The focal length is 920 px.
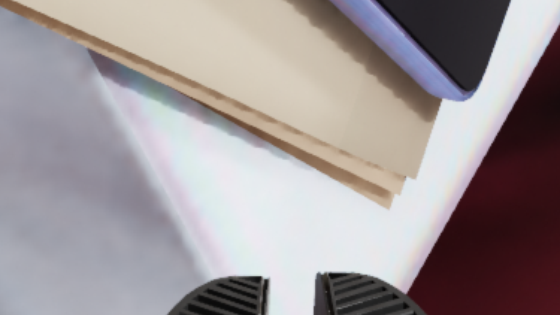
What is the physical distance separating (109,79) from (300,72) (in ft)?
0.17

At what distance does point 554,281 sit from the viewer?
0.54m

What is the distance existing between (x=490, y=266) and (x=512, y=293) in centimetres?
2.3

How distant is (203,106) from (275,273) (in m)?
0.06

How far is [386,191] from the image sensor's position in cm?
28.6

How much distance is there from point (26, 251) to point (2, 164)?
2.05 inches

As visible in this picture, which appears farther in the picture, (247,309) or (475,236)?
(475,236)

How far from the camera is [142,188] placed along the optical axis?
0.665ft

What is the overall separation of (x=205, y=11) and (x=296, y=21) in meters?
0.03

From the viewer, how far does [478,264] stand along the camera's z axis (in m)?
0.56

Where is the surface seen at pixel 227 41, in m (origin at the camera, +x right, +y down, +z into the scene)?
(-0.011, -0.024, 0.192)

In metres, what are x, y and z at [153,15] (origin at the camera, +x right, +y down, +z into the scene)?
(-0.024, -0.026, 0.173)

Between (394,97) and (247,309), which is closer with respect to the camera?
(247,309)

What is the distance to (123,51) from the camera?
0.17m

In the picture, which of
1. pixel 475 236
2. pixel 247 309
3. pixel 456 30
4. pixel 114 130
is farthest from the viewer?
pixel 475 236

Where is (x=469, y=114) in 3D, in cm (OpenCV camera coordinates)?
(6.7, -1.5, 32.6)

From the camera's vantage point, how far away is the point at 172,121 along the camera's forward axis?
0.20 meters

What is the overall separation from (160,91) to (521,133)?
17.48 inches

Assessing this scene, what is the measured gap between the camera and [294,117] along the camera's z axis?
0.22 metres

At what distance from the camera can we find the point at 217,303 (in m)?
0.16

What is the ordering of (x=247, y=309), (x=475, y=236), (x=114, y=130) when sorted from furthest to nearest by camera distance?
1. (x=475, y=236)
2. (x=114, y=130)
3. (x=247, y=309)

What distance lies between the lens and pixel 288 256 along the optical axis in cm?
25.1
